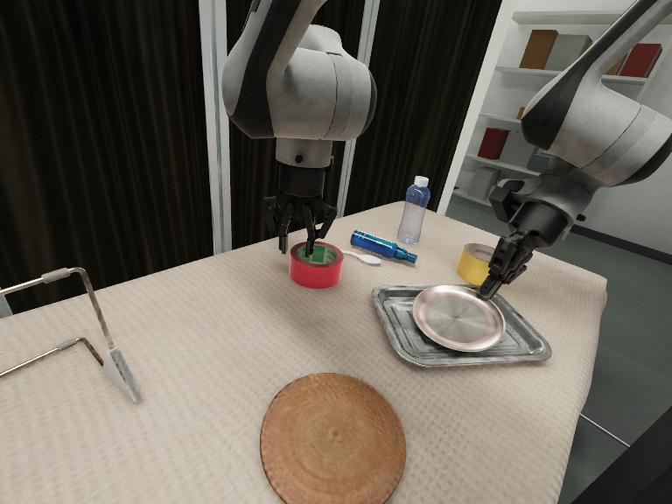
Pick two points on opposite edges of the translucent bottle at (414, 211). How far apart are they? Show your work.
Real size ≈ 14.3 cm
Edge pixels: (407, 243), (420, 186)
Size in the image = √((420 − 407)² + (243 − 186)²) = 58 px
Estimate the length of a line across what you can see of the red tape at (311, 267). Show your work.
Real size ≈ 9.6 cm
Edge pixels: (289, 263), (341, 266)
Size in the image = √((341 − 289)² + (266 − 263)²) = 52 px
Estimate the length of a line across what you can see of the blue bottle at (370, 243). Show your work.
Real size ≈ 10.6 cm
Edge pixels: (350, 236), (394, 251)
Size in the image = √((394 − 350)² + (251 − 236)²) = 46 px
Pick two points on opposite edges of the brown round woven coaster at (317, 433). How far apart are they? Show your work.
Real size ≈ 15.5 cm
Edge pixels: (260, 438), (405, 438)
Size in the image = 405 − 260 = 145 px
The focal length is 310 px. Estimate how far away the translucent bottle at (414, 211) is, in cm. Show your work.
Distance = focal length × real size / size in the image = 310 × 14.3 / 58 = 76.4 cm
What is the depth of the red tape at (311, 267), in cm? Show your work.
Distance = focal length × real size / size in the image = 310 × 9.6 / 52 = 57.2 cm
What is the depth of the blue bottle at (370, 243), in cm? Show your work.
Distance = focal length × real size / size in the image = 310 × 10.6 / 46 = 71.4 cm
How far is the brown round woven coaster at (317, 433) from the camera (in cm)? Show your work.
Distance = focal length × real size / size in the image = 310 × 15.5 / 145 = 33.1 cm
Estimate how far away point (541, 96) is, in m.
0.428
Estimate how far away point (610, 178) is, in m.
0.428
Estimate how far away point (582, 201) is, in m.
0.480
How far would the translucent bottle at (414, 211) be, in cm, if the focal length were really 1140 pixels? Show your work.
Distance = focal length × real size / size in the image = 1140 × 14.3 / 58 = 281.1 cm
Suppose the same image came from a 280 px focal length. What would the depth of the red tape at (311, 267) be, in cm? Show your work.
Distance = focal length × real size / size in the image = 280 × 9.6 / 52 = 51.7 cm
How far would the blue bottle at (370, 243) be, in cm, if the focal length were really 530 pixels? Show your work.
Distance = focal length × real size / size in the image = 530 × 10.6 / 46 = 122.1 cm
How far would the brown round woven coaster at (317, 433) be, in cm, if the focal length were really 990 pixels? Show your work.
Distance = focal length × real size / size in the image = 990 × 15.5 / 145 = 105.8 cm
